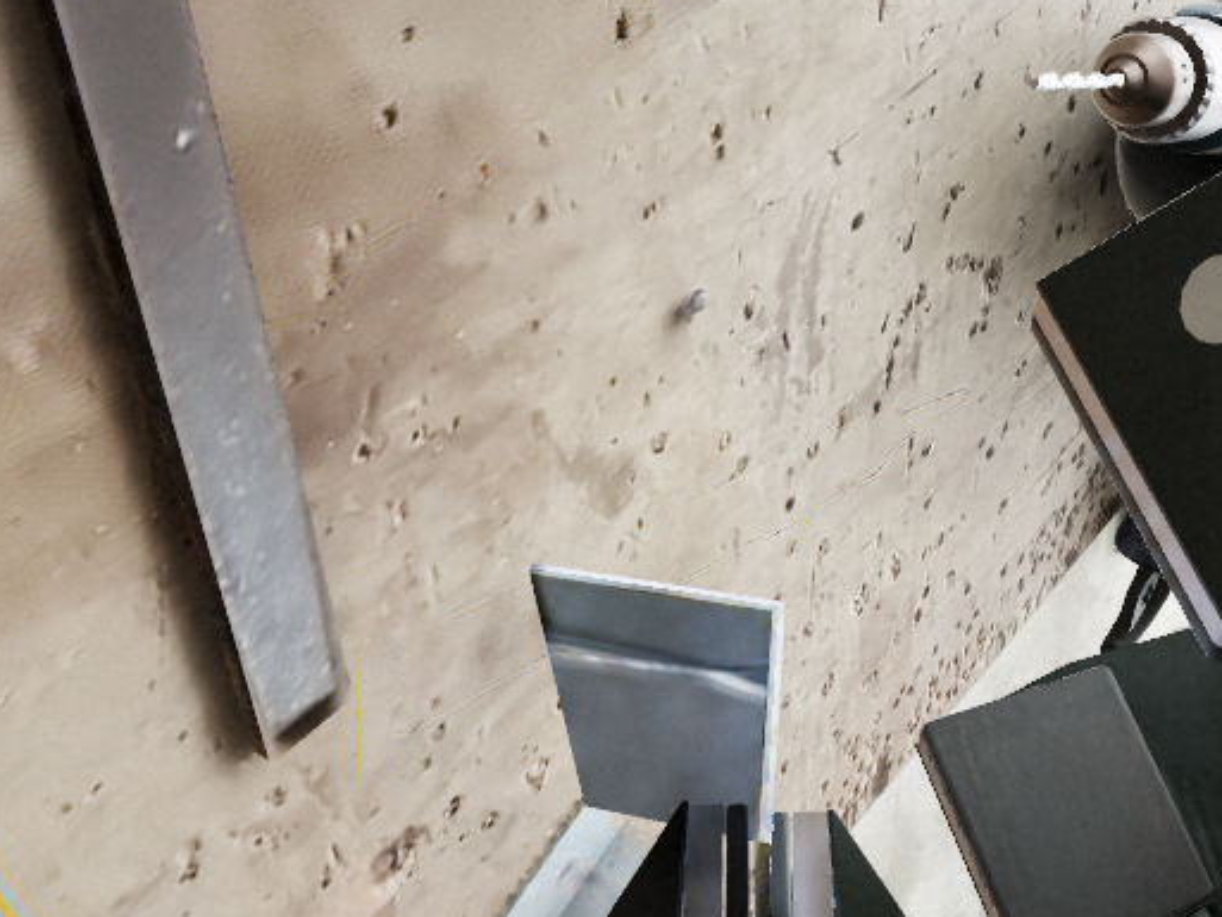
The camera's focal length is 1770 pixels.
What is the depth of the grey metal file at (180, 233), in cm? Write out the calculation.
Actual size: about 1.7 cm
Edge pixels: (107, 255), (240, 217)
Size in pixels = sqrt((240 - 107)^2 + (255 - 217)^2) = 138 px
Distance from the camera = focal length * actual size / size in pixels = 1770 * 1.7 / 138 = 21.8 cm
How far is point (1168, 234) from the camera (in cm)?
11.3
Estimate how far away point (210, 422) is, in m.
0.226
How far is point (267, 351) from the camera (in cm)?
23.0
